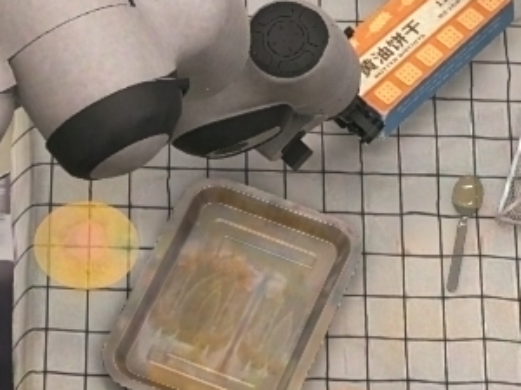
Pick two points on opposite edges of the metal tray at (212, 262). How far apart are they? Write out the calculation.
True size: about 18.5 cm
Edges: (145, 264), (321, 343)
Size in pixels = sqrt((321 - 145)^2 + (343 - 264)^2) = 193 px
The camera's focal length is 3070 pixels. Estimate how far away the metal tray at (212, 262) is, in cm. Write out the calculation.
Depth = focal length * true size / size in pixels = 3070 * 18.5 / 193 = 294.3 cm
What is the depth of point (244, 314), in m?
2.919
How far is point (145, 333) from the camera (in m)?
2.895
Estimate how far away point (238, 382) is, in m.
2.876
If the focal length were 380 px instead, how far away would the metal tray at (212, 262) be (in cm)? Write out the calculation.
Depth = focal length * true size / size in pixels = 380 * 18.5 / 193 = 36.4 cm
